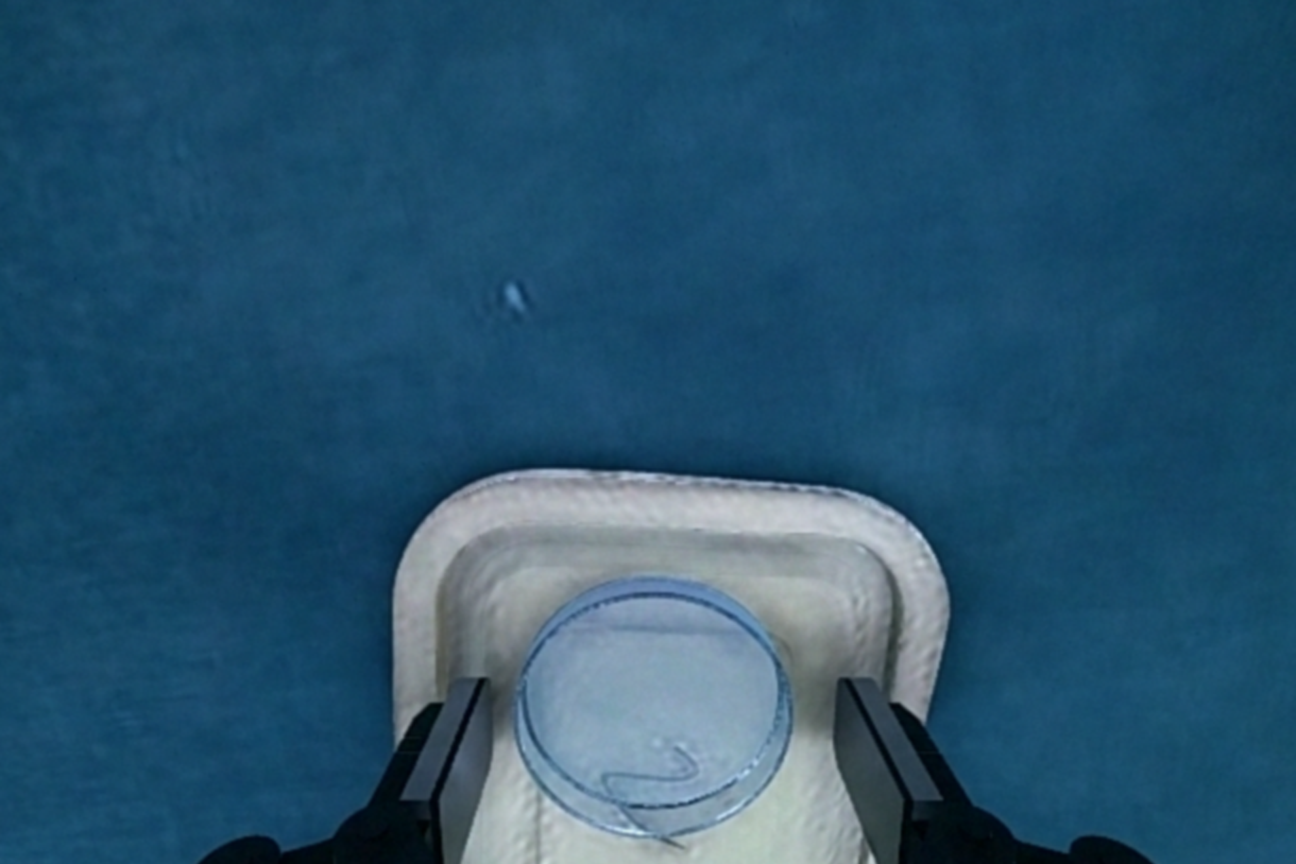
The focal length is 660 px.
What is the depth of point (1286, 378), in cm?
14.2
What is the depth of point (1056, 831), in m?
0.167
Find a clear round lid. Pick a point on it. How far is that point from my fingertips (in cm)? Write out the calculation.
Where the fingertips would meet: pixel (663, 704), depth ≈ 15.1 cm
Clear round lid: pixel (617, 701), depth ≈ 15.0 cm
Ahead = object depth - fingertip depth = 15.0 - 15.1 = -0.1 cm
Right of the fingertips ≈ -1.1 cm
Down from the fingertips ≈ -0.1 cm
Distance = √(ahead² + right² + down²) = √((-0.1)² + (-1.1)² + (-0.1)²) = 1.1 cm
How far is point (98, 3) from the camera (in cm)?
12.6
